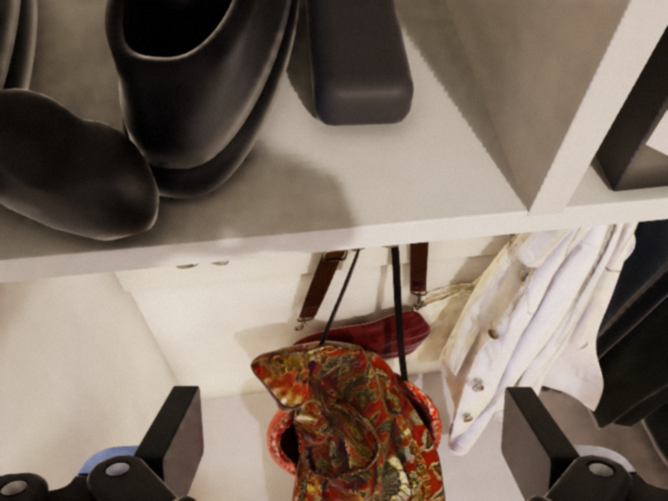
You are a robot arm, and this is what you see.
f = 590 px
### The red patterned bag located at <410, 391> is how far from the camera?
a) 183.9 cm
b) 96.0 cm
b

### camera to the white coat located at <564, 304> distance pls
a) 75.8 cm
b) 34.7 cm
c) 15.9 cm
a

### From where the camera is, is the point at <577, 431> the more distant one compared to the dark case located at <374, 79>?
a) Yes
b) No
a

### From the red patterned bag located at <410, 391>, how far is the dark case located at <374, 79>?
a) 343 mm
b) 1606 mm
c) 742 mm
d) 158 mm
c

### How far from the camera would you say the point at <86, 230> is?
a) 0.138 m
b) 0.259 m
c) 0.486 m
b

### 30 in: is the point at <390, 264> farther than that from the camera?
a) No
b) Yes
b

